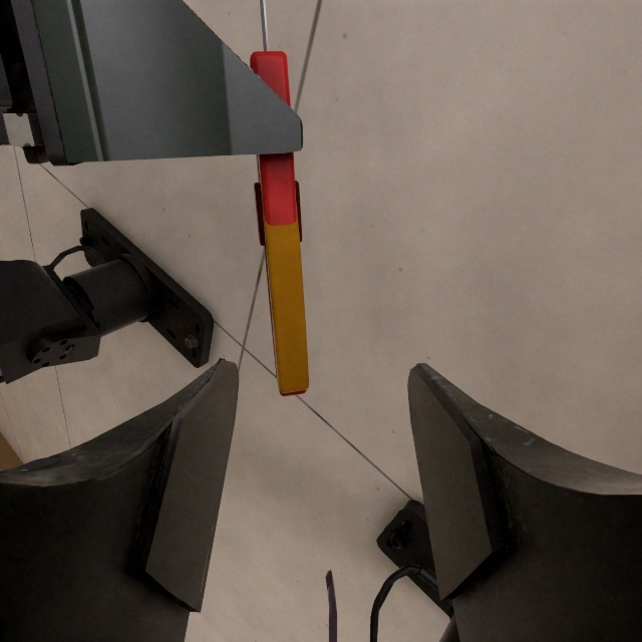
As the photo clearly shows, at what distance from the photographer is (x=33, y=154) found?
155 millimetres

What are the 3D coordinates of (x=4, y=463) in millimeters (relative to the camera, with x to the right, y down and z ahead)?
(-1046, 472, 1520)

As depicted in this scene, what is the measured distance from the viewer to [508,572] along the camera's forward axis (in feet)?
0.26

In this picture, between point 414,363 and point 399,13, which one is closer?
point 399,13

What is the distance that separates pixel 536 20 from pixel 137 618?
225 millimetres

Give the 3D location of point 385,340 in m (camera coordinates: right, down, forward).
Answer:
(0.041, 0.012, 0.292)

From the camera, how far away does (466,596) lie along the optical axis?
0.10 metres

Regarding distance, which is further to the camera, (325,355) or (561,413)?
(325,355)

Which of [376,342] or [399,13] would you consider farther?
[376,342]

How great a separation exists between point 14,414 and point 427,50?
144.2cm

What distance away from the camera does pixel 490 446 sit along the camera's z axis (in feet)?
0.28

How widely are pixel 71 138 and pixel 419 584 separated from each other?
367mm

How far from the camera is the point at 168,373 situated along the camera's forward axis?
0.52 m

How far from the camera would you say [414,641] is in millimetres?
412

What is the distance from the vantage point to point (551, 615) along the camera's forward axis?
0.213 feet

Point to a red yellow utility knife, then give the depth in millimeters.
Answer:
[269, 192], 189 millimeters

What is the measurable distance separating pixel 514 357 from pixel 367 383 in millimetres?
107

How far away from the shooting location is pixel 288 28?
0.811 feet
